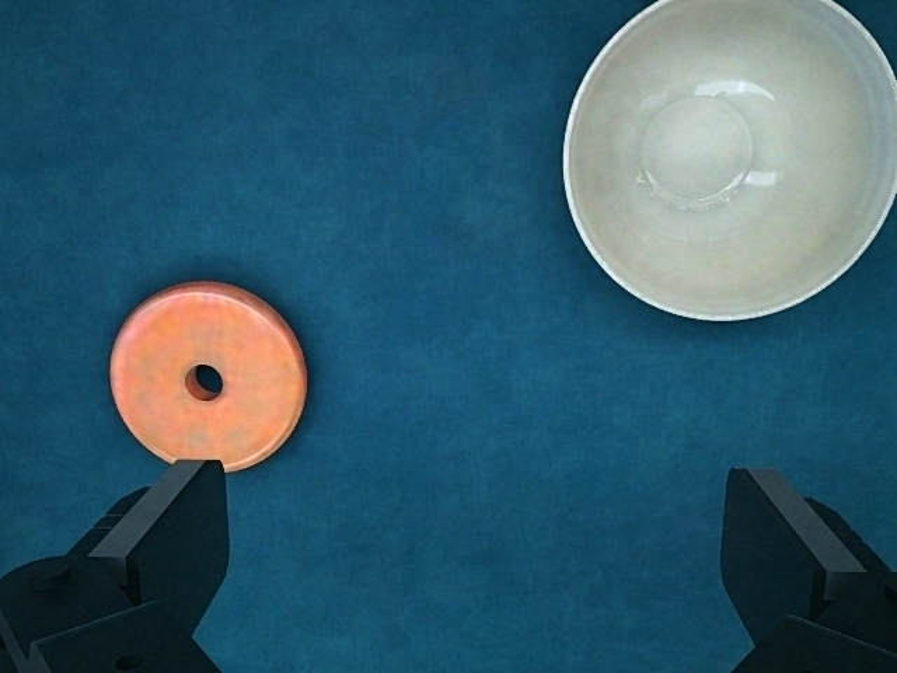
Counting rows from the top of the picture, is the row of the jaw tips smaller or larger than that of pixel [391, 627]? smaller
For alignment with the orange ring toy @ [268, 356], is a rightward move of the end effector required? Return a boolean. false
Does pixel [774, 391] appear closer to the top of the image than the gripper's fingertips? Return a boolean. true
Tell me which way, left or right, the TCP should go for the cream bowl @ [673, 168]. right
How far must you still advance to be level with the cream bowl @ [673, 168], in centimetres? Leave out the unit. 22.3
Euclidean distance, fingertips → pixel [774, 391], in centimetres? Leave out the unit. 26.7
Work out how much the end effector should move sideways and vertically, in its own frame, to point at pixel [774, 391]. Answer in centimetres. right: 13.3, down: 4.9
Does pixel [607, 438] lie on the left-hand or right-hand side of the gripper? right
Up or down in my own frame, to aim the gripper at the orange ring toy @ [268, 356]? down
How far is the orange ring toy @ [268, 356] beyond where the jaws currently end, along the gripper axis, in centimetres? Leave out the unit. 21.6
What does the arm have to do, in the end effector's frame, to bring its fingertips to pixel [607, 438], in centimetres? right: 6.0, down: 7.2, forward: 22.8
